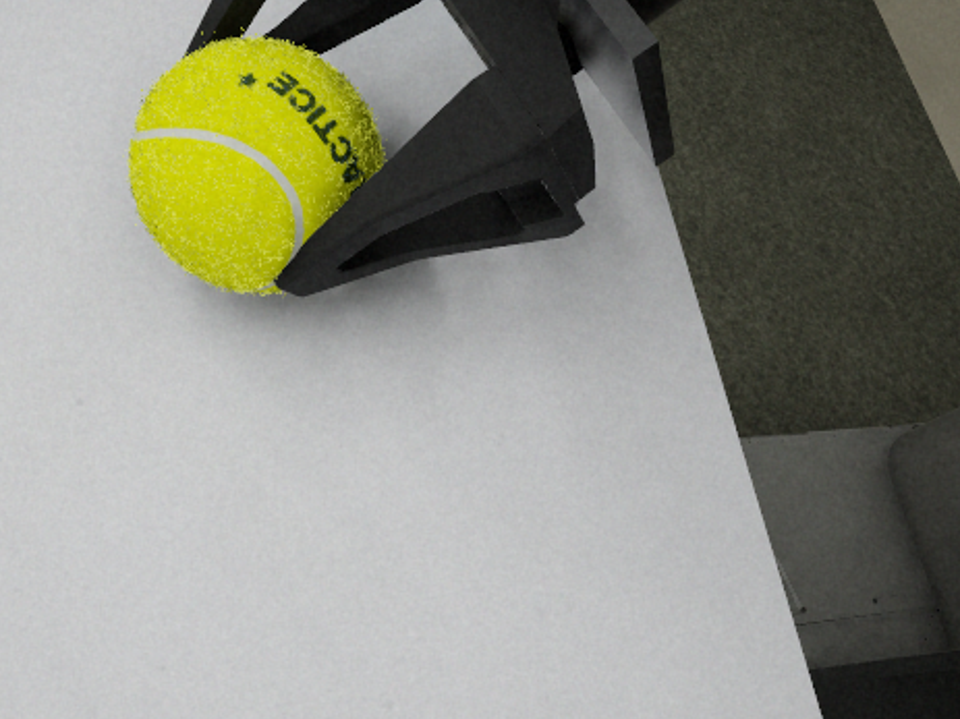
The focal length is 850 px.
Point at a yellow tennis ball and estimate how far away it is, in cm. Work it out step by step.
Pixel: (235, 208)
Endpoints: (165, 252), (319, 58)
Size in pixels = √((319 − 165)² + (252 − 58)²) = 248 px
Physical size ≈ 6.2 cm
Distance = focal length × physical size ÷ size in pixels = 850 × 6.2 ÷ 248 = 21.2 cm
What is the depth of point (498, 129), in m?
0.173
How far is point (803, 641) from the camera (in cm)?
67.0
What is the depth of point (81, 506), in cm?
21.4
